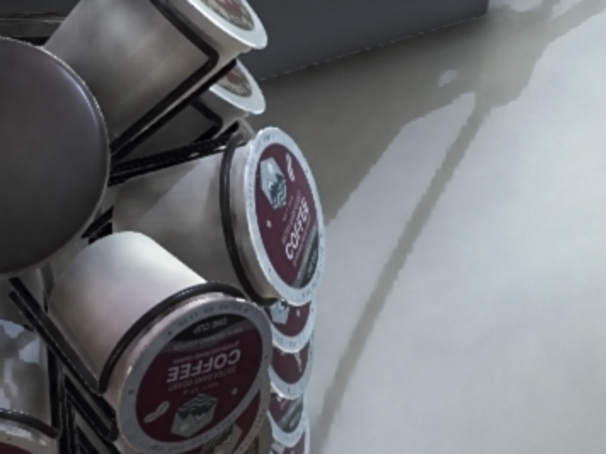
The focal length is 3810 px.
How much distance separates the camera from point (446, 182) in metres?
1.361

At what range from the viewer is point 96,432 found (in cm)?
107.9

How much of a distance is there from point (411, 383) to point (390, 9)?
0.432ft

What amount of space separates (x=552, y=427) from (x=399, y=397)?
5.5 centimetres

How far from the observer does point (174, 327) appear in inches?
39.19

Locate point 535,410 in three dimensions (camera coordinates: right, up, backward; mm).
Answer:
(82, -65, -1337)

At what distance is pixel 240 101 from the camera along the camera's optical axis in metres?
1.087

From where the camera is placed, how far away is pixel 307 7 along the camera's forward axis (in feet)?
4.295

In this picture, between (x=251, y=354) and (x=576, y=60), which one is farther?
(x=576, y=60)

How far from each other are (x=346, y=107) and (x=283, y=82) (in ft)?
0.081

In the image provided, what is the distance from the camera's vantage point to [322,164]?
136.3 centimetres

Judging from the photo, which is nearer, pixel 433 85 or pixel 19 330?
pixel 19 330

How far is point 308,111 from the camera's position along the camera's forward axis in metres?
1.368

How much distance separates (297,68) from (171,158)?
308mm

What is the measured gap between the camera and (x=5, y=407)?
3.373 feet

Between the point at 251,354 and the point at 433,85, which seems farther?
the point at 433,85

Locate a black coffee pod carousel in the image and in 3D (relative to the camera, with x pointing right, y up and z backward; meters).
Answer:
(22, 172), at (-0.073, 0.014, -1.004)

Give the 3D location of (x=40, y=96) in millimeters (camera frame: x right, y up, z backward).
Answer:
(-69, 35, -1010)
